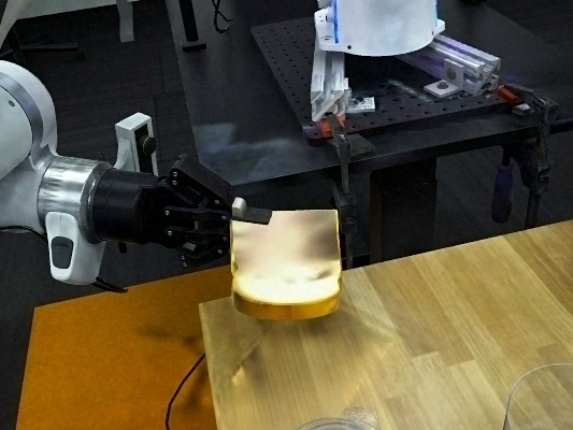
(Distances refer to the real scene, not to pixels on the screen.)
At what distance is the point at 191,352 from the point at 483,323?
3.466ft

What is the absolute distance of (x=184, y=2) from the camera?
1061mm

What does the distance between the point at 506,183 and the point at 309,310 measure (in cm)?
49.7

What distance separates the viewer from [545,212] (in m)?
1.822

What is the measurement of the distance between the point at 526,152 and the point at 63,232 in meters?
0.587

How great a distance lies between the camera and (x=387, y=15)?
79.0cm

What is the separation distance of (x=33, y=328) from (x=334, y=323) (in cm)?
128.4

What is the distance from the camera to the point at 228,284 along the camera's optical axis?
1689mm

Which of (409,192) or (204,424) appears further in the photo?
(204,424)

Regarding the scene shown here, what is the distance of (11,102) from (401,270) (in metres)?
0.416

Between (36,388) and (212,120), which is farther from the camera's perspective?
(36,388)

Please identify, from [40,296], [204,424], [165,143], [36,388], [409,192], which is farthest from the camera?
[165,143]

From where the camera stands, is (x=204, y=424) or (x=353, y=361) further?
(x=204, y=424)

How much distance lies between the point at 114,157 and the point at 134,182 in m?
1.818

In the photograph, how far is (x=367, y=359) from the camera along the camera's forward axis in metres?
0.541

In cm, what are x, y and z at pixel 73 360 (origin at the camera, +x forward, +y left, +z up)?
(151.3, 53.8, -36.8)

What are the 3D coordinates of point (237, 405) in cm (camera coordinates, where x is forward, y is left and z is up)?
(51.3, 4.2, -16.3)

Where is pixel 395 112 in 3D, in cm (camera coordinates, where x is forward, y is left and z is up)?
(81.3, -14.7, 13.9)

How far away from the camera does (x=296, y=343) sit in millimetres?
563

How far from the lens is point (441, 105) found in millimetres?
816

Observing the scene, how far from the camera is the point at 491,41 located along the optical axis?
101.8 centimetres

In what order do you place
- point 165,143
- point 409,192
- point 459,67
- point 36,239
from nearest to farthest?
point 459,67 → point 409,192 → point 36,239 → point 165,143

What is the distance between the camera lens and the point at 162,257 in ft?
5.945
